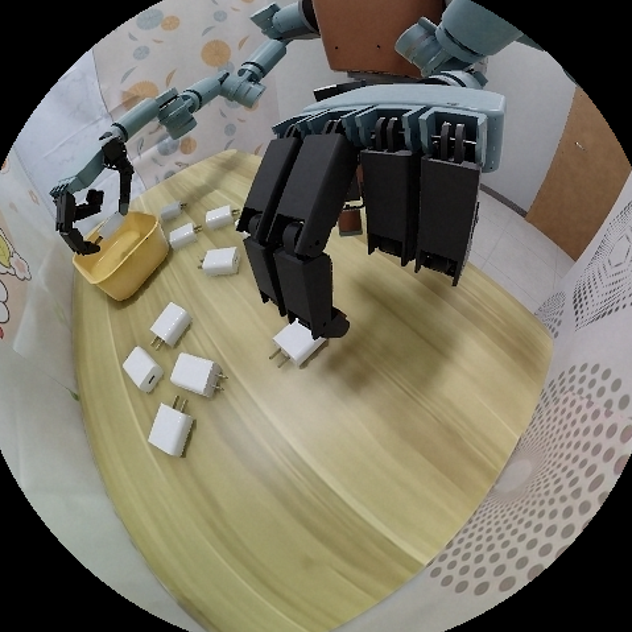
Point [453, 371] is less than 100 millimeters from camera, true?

no

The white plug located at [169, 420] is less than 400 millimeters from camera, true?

yes

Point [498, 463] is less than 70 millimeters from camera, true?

no

